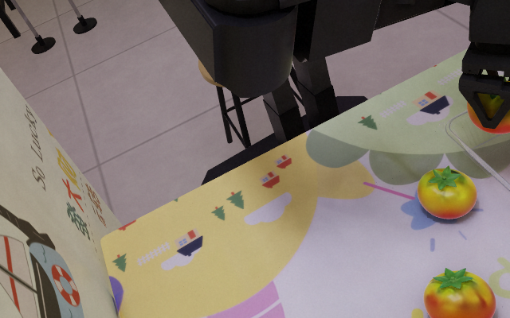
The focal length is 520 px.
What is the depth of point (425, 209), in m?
0.734
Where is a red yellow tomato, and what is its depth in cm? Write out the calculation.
Pixel: (449, 188)
Edge pixels: (420, 179), (473, 207)
Size in pixels = sqrt((473 - 420)^2 + (207 - 179)^2) = 60 px
Actual size ≈ 7.5 cm
Distance = focal length * actual size / size in pixels = 520 * 7.5 / 60 = 65.0 cm
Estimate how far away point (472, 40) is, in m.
0.584
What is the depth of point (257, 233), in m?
0.786
